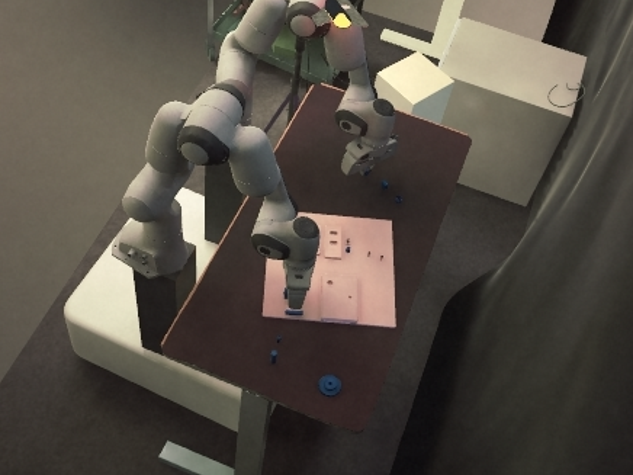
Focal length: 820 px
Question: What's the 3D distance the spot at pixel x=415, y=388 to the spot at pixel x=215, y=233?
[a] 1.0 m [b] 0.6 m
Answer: [a]

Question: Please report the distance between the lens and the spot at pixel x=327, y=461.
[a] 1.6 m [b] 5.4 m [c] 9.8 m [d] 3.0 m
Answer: [d]

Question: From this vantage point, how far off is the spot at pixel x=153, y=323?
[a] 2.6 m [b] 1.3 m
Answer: [a]

